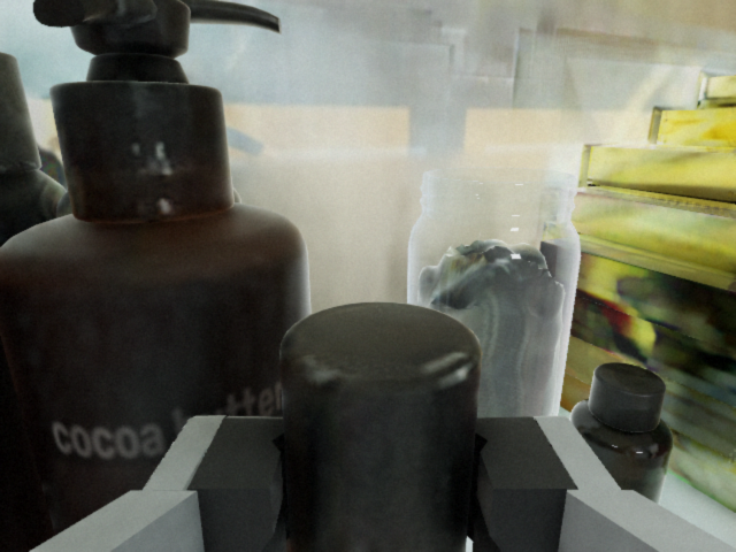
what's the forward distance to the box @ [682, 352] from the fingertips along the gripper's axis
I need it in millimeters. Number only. 167
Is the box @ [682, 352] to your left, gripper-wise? No
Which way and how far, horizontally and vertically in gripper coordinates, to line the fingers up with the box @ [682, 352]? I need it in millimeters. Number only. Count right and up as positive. [169, -63]
